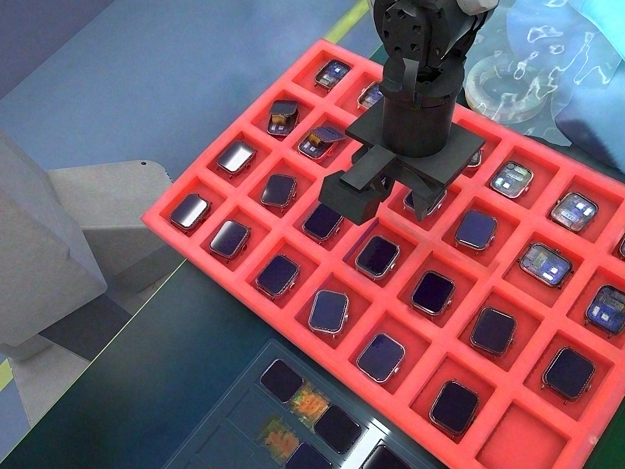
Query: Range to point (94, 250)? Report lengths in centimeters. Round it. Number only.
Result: 107
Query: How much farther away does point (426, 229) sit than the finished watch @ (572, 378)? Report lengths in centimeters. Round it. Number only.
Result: 11
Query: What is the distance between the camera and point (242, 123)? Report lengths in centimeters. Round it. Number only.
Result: 69
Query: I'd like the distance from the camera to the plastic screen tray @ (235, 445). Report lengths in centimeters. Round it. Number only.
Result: 54
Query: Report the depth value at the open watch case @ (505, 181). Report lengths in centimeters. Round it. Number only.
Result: 61
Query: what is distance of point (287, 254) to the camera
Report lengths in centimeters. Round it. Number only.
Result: 61
